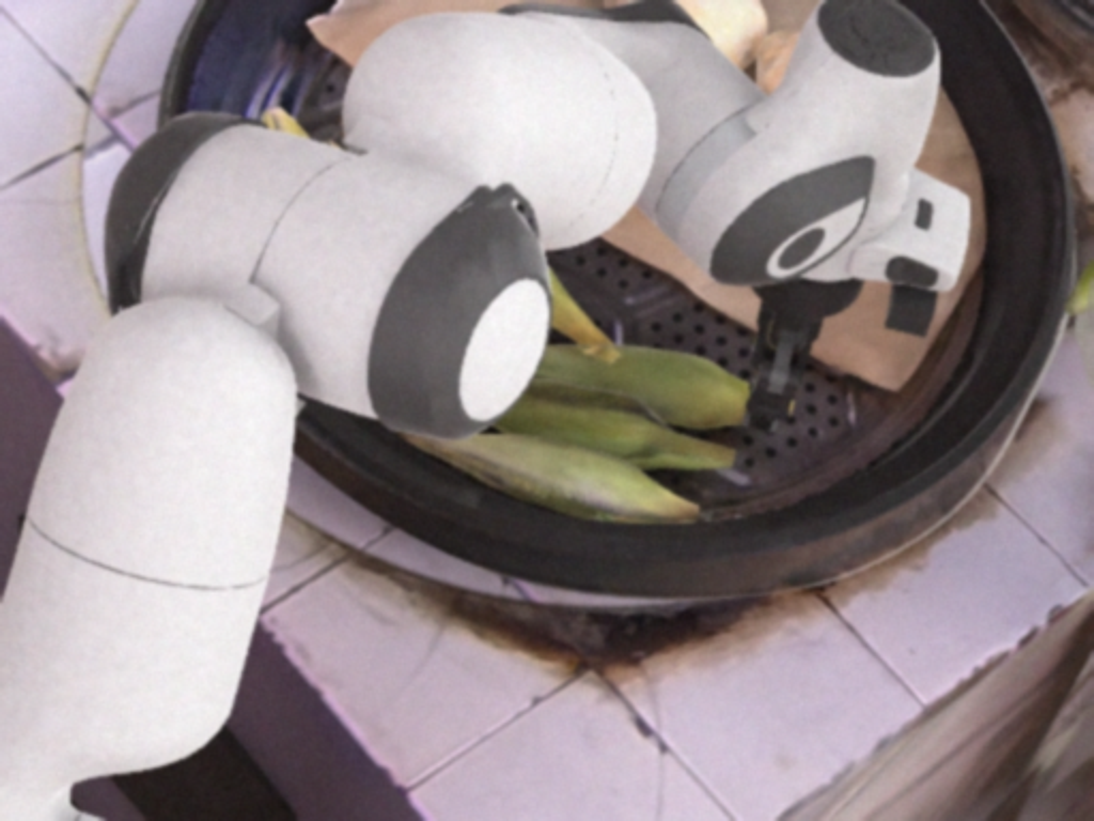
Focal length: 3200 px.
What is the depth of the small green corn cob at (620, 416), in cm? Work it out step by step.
True size: about 4.3 cm
Endpoints: (610, 455), (627, 393)
Size in pixels = sqrt((627 - 610)^2 + (455 - 393)^2) = 64 px
Distance from the camera = focal length * true size / size in pixels = 3200 * 4.3 / 64 = 215.0 cm
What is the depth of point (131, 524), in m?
1.360
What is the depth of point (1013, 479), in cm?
210.4
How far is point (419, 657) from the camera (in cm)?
197.3
